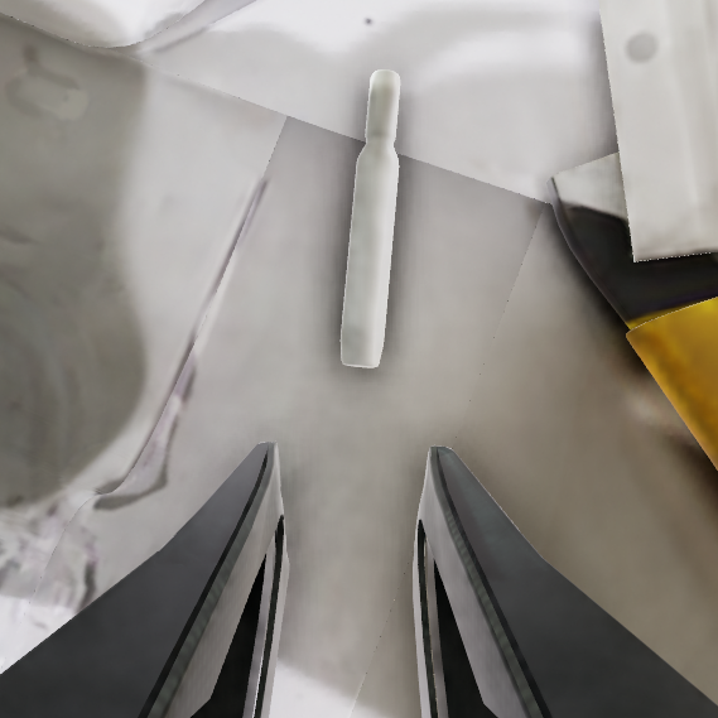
[request] The surface at [104, 645] is it farther from camera than the surface at [593, 15]?
[reply] Nope.
[request] Depth of the small grey tube seen at [381, 101] from the viewer? (in cm) Round it.
[reply] 12
[request] quick q: the surface at [429, 167] under 17cm from the cam?
[reply] Yep.
[request] Judging from the image, how far is the surface at [297, 434] from the small grey tube seen at [381, 101]? (in cm) Round it.
[reply] 7
